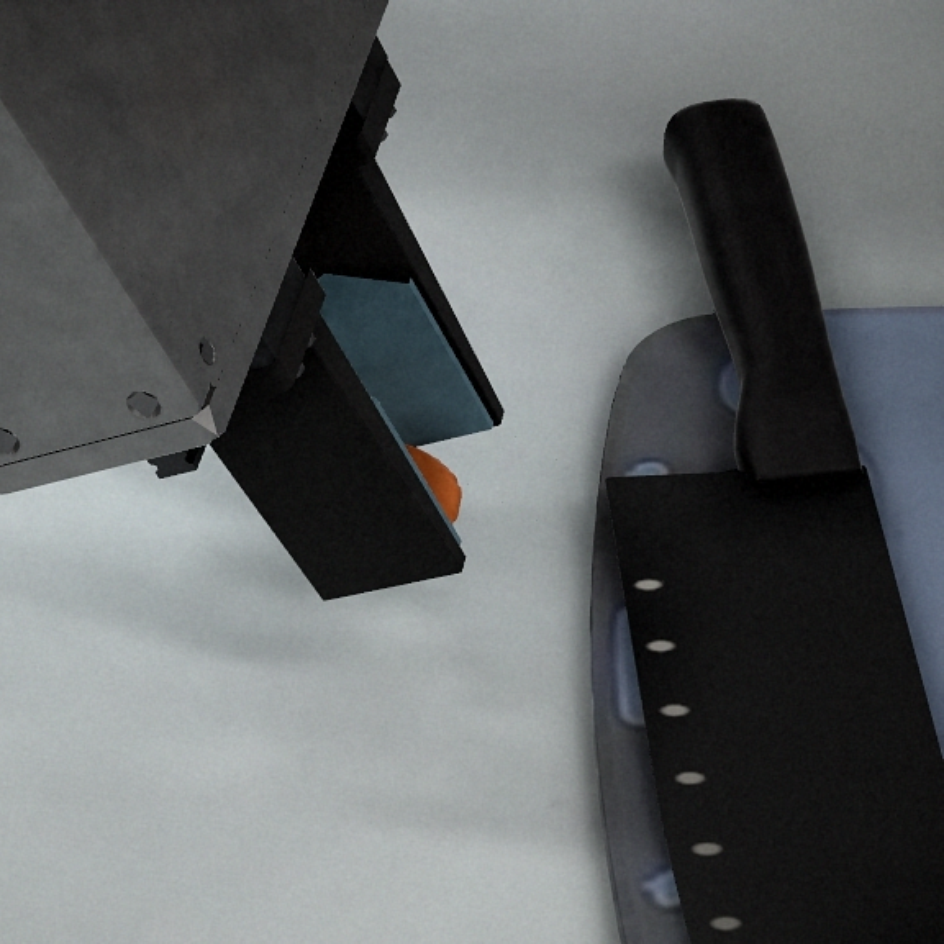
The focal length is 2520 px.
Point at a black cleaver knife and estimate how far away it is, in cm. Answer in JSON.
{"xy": [715, 567], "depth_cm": 52.0}
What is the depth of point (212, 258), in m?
0.397
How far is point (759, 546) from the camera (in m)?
0.524
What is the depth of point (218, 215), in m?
0.402
